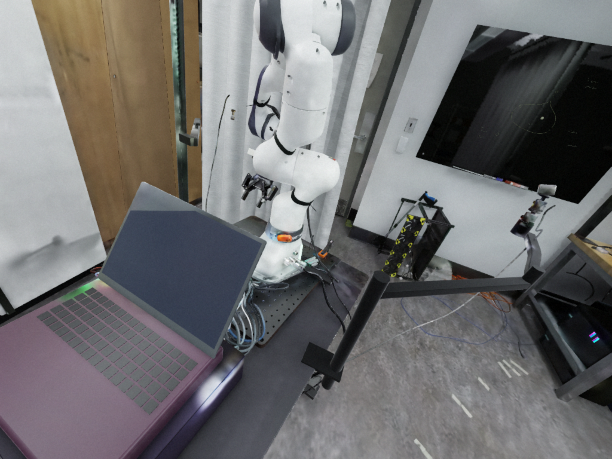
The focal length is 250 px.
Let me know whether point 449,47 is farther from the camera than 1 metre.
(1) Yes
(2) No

1

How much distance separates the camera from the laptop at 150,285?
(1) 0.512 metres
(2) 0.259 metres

1

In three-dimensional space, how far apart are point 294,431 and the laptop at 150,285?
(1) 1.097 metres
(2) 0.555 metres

1

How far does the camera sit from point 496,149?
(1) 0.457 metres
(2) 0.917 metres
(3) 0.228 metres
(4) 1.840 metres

4

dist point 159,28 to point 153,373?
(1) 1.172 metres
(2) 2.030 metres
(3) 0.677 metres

2

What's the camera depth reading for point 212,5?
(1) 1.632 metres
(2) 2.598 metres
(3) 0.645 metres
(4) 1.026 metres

4

